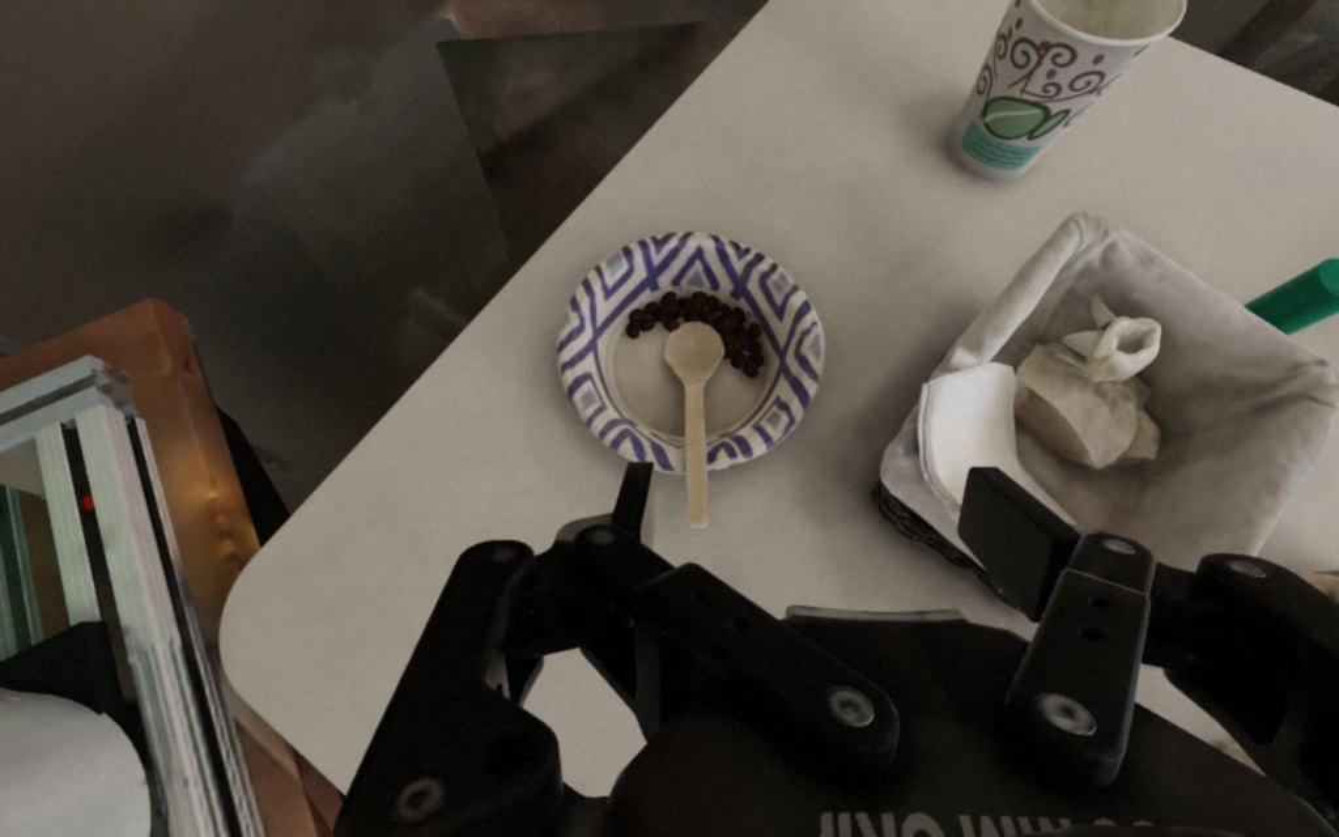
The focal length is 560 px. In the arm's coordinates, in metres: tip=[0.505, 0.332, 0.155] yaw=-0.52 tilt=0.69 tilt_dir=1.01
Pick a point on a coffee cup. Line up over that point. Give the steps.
Coffee cup: pixel (1084, 37)
Where the gripper would land: (735, 544)
Offset right in the image: about 0.174 m
Offset up in the image: about 0.253 m
Image right, in the arm's axes = (cos(yaw), sin(yaw)) = (cos(-0.52), sin(-0.52)) = (0.868, -0.497)
Image up, in the arm's axes = (-sin(yaw), cos(yaw)) = (0.497, 0.868)
Move = offset right * image right + offset up * image up = 0.174 * (0.868, -0.497) + 0.253 * (0.497, 0.868) = (0.277, 0.133) m
Goal = tip + move = (0.505, 0.332) + (0.277, 0.133) = (0.782, 0.465) m
Distance to move = sqrt(0.277^2 + 0.133^2) = 0.307 m
Already lined up (within 0.02 m)? 0.307 >= 0.02, so no
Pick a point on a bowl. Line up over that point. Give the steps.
Bowl: pixel (606, 390)
Where the gripper would land: (735, 544)
Offset right in the image: about -0.077 m
Offset up in the image: about 0.086 m
Image right, in the arm's axes = (cos(yaw), sin(yaw)) = (cos(-0.52), sin(-0.52)) = (0.868, -0.497)
Image up, in the arm's axes = (-sin(yaw), cos(yaw)) = (0.497, 0.868)
Move = offset right * image right + offset up * image up = -0.077 * (0.868, -0.497) + 0.086 * (0.497, 0.868) = (-0.024, 0.113) m
Goal = tip + move = (0.505, 0.332) + (-0.024, 0.113) = (0.481, 0.445) m
Distance to move = sqrt((-0.024)^2 + 0.113^2) = 0.116 m
Already lined up (within 0.02 m)? 0.116 >= 0.02, so no
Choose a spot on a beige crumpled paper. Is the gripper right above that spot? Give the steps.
Beige crumpled paper: pixel (1146, 425)
Where the gripper would land: (735, 544)
Offset right in the image: about 0.222 m
Offset up in the image: about 0.065 m
Image right, in the arm's axes = (cos(yaw), sin(yaw)) = (cos(-0.52), sin(-0.52)) = (0.868, -0.497)
Image up, in the arm's axes = (-sin(yaw), cos(yaw)) = (0.497, 0.868)
Move = offset right * image right + offset up * image up = 0.222 * (0.868, -0.497) + 0.065 * (0.497, 0.868) = (0.225, -0.054) m
Goal = tip + move = (0.505, 0.332) + (0.225, -0.054) = (0.730, 0.278) m
Distance to move = sqrt(0.225^2 + (-0.054)^2) = 0.231 m
Lined up (within 0.02 m)? 0.231 >= 0.02, so no
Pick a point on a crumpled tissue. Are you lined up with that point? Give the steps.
Crumpled tissue: pixel (1105, 395)
Where the gripper would land: (735, 544)
Offset right in the image: about 0.198 m
Offset up in the image: about 0.080 m
Image right, in the arm's axes = (cos(yaw), sin(yaw)) = (cos(-0.52), sin(-0.52)) = (0.868, -0.497)
Image up, in the arm's axes = (-sin(yaw), cos(yaw)) = (0.497, 0.868)
Move = offset right * image right + offset up * image up = 0.198 * (0.868, -0.497) + 0.080 * (0.497, 0.868) = (0.212, -0.029) m
Goal = tip + move = (0.505, 0.332) + (0.212, -0.029) = (0.717, 0.303) m
Distance to move = sqrt(0.212^2 + (-0.029)^2) = 0.214 m
Lined up (within 0.02 m)? 0.214 >= 0.02, so no
